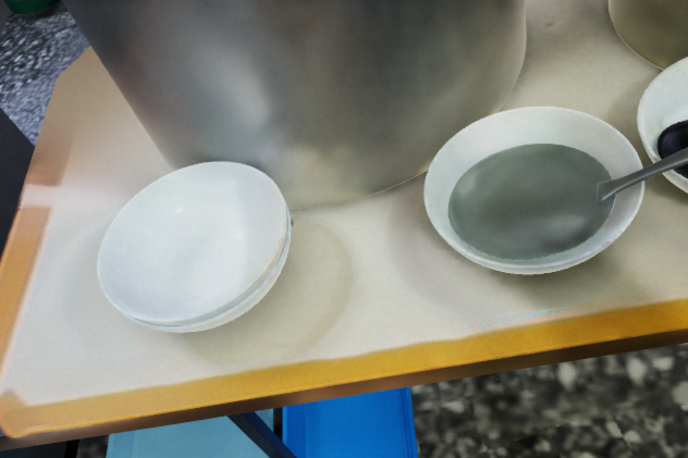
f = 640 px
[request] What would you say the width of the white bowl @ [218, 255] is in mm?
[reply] Probably around 173 millimetres.
